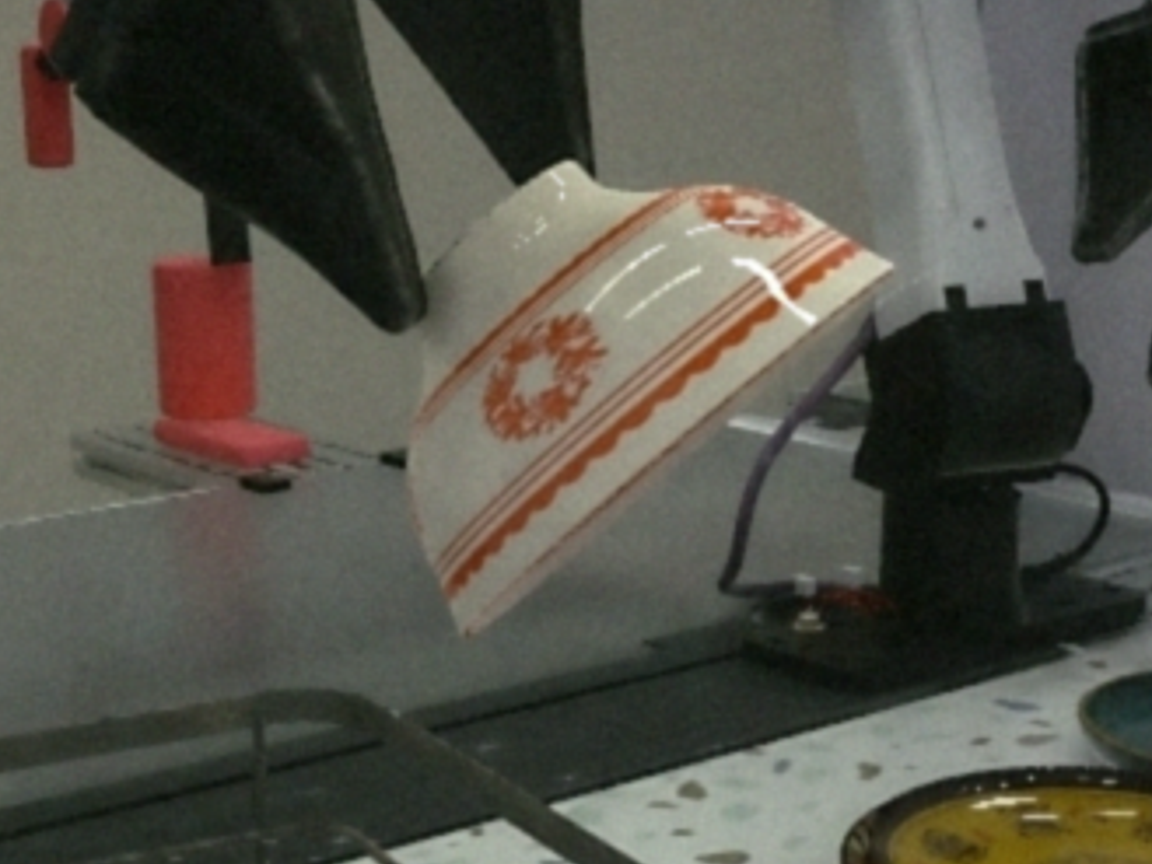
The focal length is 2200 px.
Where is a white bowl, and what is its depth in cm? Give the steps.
Pixel: (646, 316)
Edges: (406, 492), (752, 192)
Apparent size = √((752 - 406)² + (492 - 192)²) = 458 px
Real size ≈ 8.9 cm
Distance = focal length × real size / apparent size = 2200 × 8.9 / 458 = 42.8 cm
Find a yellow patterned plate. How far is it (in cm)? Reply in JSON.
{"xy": [1024, 855], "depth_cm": 75.3}
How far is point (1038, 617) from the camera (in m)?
1.013
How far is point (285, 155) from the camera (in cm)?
43.7
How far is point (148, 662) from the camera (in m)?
1.019
